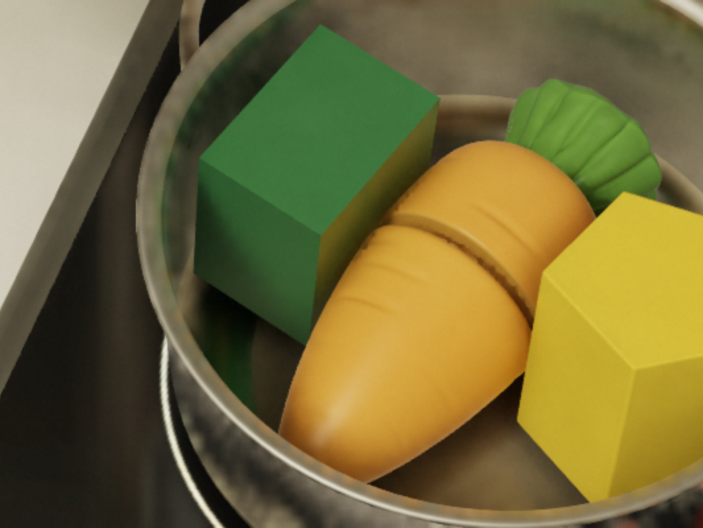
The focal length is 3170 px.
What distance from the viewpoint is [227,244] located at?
22.26 inches

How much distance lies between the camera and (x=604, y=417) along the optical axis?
0.541 meters

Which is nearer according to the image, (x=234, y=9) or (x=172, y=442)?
(x=172, y=442)

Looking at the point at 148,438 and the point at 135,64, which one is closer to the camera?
the point at 148,438

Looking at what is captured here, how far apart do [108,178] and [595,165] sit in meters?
0.095

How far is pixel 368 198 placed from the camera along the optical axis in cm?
55.5

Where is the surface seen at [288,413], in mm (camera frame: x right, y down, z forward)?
(-11, 26, 547)

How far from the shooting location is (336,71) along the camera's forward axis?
1.839 feet

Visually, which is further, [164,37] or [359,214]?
[164,37]

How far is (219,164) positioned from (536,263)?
58 mm

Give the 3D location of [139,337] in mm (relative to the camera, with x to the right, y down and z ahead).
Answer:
(-39, 13, 583)

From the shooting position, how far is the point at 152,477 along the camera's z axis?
1.860 ft

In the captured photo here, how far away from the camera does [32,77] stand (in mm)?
618

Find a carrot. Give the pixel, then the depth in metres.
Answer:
(369, 379), 0.541 metres

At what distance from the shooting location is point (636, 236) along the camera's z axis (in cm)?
54.6

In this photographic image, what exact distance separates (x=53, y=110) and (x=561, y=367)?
4.92 inches

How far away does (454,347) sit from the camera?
545mm

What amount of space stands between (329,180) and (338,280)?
26 mm
